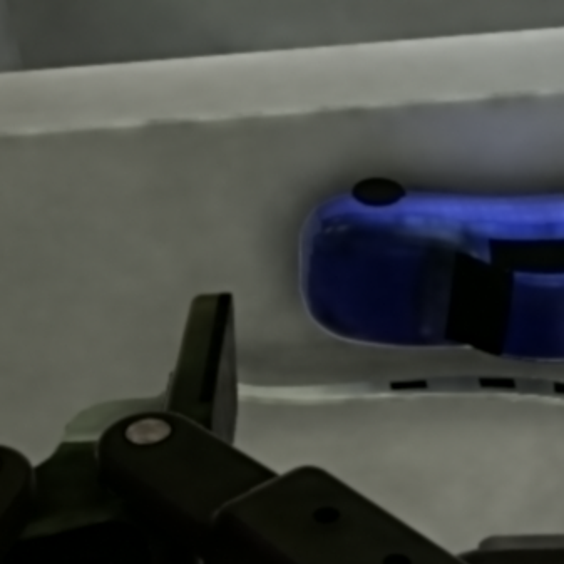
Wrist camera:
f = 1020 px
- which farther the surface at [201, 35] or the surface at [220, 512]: The surface at [201, 35].
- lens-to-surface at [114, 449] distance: 0.11 meters.
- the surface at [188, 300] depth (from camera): 0.21 meters.
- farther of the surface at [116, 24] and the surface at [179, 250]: The surface at [116, 24].
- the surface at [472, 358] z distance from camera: 0.22 meters.
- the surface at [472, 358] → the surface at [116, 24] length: 0.22 meters.
